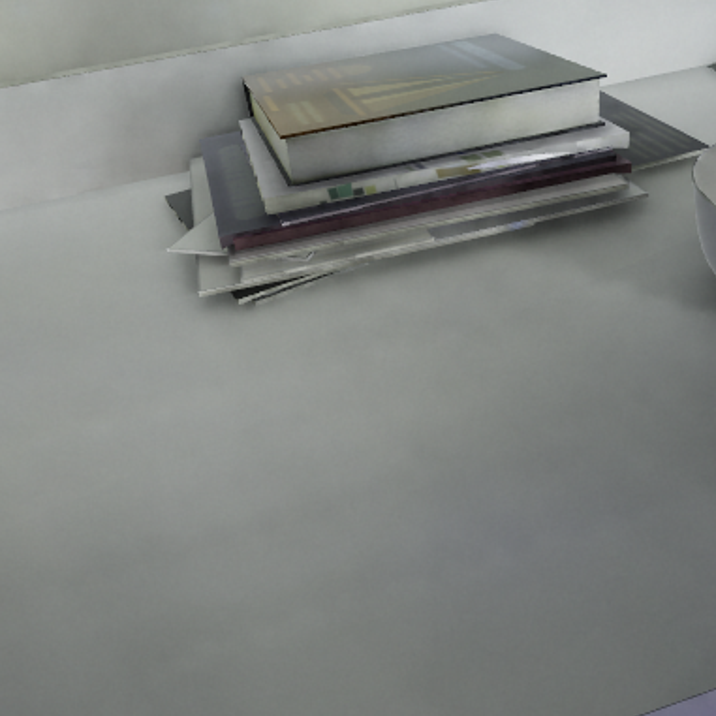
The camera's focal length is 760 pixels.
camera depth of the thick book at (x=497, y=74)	552 mm
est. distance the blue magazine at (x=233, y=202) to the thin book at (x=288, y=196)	55 mm
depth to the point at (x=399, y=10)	675 mm
